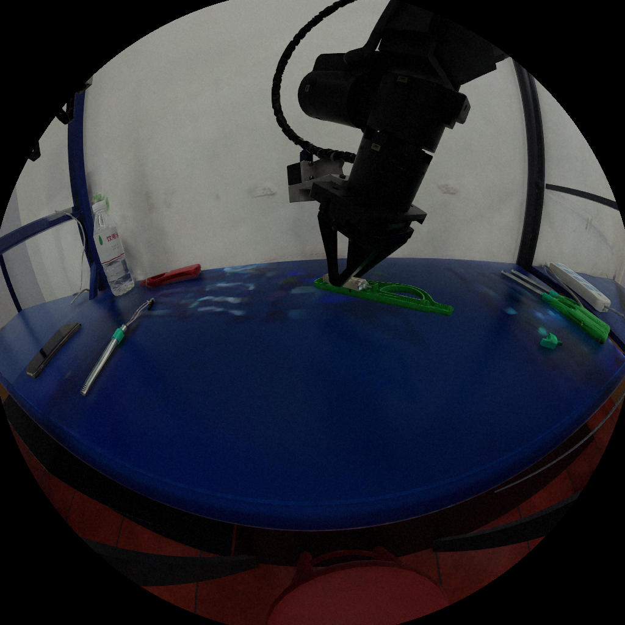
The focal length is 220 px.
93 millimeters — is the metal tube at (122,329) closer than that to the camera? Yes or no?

No

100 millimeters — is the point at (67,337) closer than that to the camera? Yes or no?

No

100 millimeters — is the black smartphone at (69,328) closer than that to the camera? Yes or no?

No

